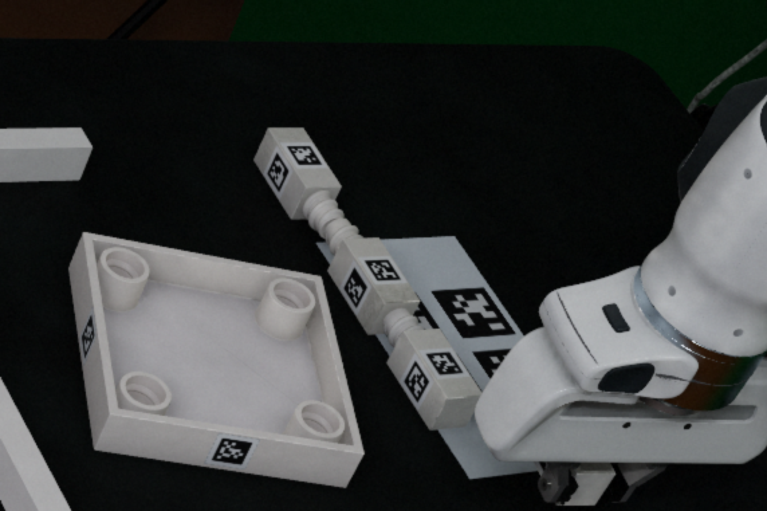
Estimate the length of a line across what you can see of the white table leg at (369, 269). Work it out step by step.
Physical size ≈ 4.1 cm
Endpoints: (339, 289), (391, 256)
Size in pixels = √((391 - 339)² + (289 - 256)²) = 62 px
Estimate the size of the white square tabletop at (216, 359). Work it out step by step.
Physical size ≈ 16.9 cm
Endpoints: (79, 339), (347, 379)
Size in pixels = √((347 - 79)² + (379 - 339)²) = 271 px
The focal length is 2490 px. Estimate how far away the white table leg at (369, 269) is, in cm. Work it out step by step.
Depth = focal length · physical size / size in pixels = 2490 · 4.1 / 62 = 164.7 cm
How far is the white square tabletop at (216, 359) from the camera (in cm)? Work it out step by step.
Depth = focal length · physical size / size in pixels = 2490 · 16.9 / 271 = 155.3 cm
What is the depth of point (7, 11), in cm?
306.8
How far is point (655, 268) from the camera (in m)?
1.408
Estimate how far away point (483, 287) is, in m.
1.743
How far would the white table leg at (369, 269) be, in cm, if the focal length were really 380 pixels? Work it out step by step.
Depth = focal length · physical size / size in pixels = 380 · 4.1 / 62 = 25.1 cm
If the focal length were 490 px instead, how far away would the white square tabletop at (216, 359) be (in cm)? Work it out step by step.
Depth = focal length · physical size / size in pixels = 490 · 16.9 / 271 = 30.6 cm
